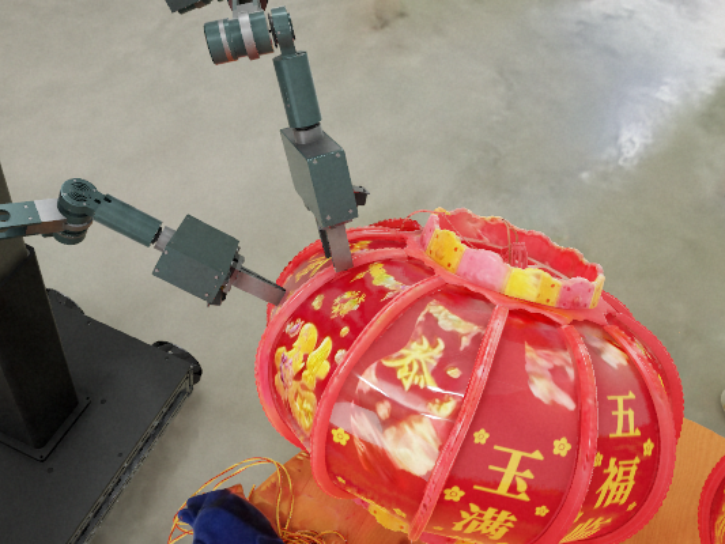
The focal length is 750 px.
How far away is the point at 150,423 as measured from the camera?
173.1cm

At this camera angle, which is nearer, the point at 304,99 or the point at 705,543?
the point at 304,99

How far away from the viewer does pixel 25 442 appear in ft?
5.387

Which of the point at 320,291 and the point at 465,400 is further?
the point at 320,291

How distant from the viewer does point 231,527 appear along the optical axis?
3.567ft

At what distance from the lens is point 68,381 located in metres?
1.632

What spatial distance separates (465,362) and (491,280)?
12.1 centimetres

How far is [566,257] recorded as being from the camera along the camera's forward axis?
43.94 inches

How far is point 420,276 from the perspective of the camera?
95.7 cm

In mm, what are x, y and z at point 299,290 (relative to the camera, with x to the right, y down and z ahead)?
(-79, 23, 965)

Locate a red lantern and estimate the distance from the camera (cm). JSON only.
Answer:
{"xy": [427, 378], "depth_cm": 84.8}

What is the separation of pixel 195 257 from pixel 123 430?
90.4cm

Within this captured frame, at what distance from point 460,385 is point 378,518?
320 mm

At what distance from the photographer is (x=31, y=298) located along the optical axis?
1.366 m

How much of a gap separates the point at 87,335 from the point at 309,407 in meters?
1.115

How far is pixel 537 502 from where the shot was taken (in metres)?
0.839

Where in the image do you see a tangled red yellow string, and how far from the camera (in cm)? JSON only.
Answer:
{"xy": [299, 539], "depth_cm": 113.3}

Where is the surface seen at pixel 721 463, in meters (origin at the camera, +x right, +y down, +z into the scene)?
(0.490, 0.261, 1.016)
